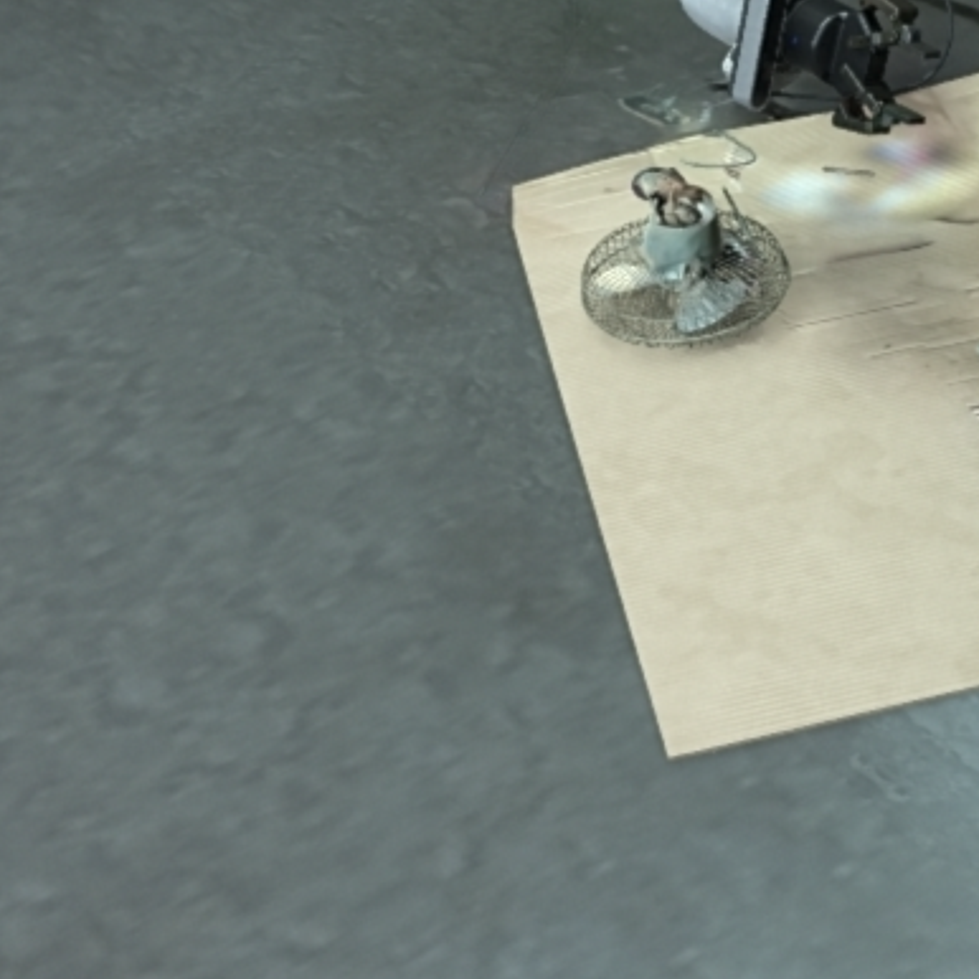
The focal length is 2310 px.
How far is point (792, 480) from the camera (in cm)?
227.9
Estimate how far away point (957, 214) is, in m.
2.602
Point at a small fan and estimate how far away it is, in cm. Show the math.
Location: (691, 257)
Edges: (646, 343), (732, 197)
Size in the image = √((732 - 646)² + (343 - 197)²) = 169 px
True size ≈ 18.2 cm
Distance from the camera = focal length × true size / size in the image = 2310 × 18.2 / 169 = 248.8 cm
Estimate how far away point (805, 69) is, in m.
2.259
